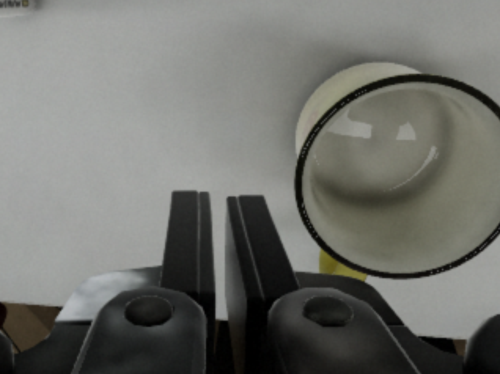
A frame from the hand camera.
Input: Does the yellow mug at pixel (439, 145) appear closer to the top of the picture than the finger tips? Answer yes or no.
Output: yes
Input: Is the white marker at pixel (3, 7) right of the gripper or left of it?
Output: left
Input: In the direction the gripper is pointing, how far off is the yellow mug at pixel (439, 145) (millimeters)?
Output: 197
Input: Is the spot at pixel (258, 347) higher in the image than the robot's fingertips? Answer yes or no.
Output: no
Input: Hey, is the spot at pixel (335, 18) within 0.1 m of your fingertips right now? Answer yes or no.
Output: no
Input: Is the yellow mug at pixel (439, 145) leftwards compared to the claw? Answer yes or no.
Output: no
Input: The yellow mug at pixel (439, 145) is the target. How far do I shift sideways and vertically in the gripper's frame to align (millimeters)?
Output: 139 right / 37 down
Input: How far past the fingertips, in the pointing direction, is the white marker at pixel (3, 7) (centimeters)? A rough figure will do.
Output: 20
